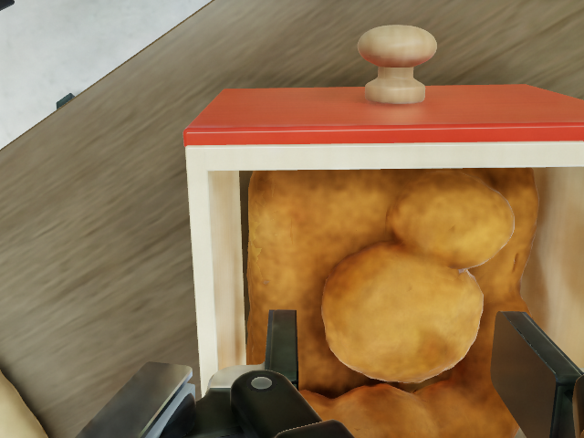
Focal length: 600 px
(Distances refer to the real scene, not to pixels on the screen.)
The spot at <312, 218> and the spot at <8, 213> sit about 14.2 centimeters from each other.
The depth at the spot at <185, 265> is 25.9 centimeters.
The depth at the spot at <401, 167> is 14.5 centimeters.
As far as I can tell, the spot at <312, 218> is 18.4 centimeters from the camera.
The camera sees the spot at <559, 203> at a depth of 18.4 centimeters.
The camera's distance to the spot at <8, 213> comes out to 25.2 centimeters.
